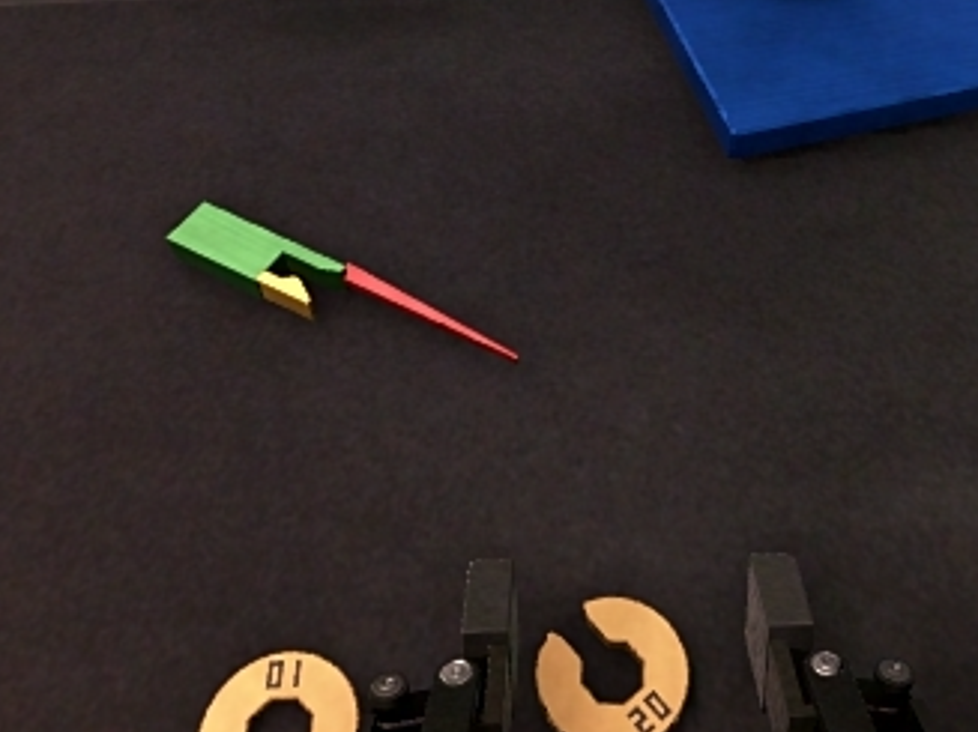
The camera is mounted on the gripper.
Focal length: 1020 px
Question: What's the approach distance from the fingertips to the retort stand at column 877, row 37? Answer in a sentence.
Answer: Depth-wise, along the approach, the retort stand at column 877, row 37 lies in front of the fingers by 159 mm.

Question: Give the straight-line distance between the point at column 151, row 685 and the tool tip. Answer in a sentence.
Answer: The gap between the jaw tips and the point at column 151, row 685 is about 95 mm.

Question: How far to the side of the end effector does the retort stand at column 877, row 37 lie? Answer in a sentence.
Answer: Compared with the fingertips, the retort stand at column 877, row 37 sits off to the side by 82 mm to the right.

